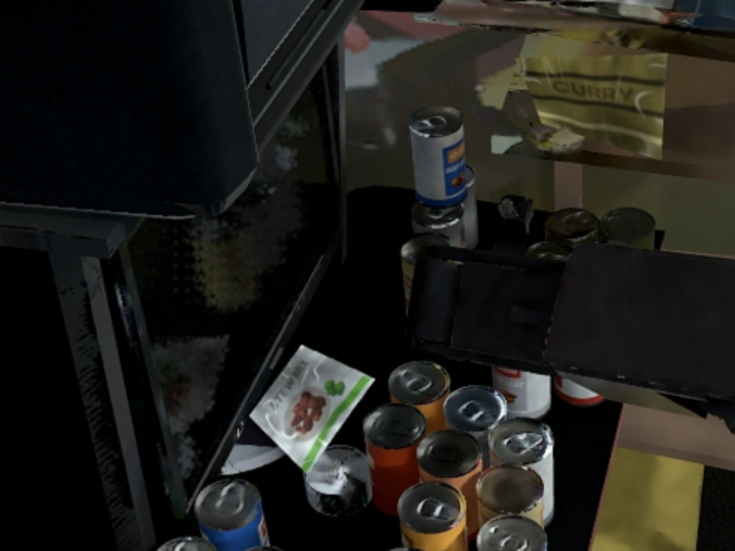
- camera depth of the point at [75, 153]: 834 mm
- larger camera distance the point at [232, 497] or the point at [139, 17]: The point at [232, 497]
- the point at [32, 91] depth (from camera): 812 mm
- range to the point at [371, 420]: 1160 mm
- the point at [136, 291] z distance from camera: 970 mm
- camera-to-point at [138, 338] distance: 983 mm
